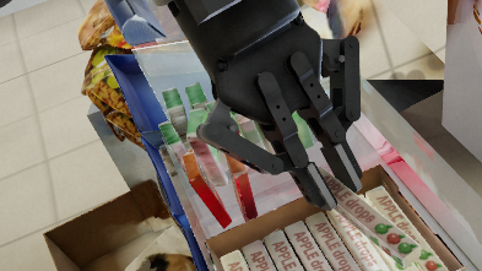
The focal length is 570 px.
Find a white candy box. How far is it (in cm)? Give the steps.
Position in the image: (351, 207)
Opposite edges: (355, 227), (372, 207)
Size in the image = sqrt((372 - 355)**2 + (227 - 207)**2) = 26 px
Real size ~ 1.8 cm
Distance = focal length * real size / size in the image = 570 * 1.8 / 26 = 39.5 cm
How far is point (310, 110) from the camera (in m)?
0.391
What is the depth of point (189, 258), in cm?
145.3
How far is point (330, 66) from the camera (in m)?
0.399
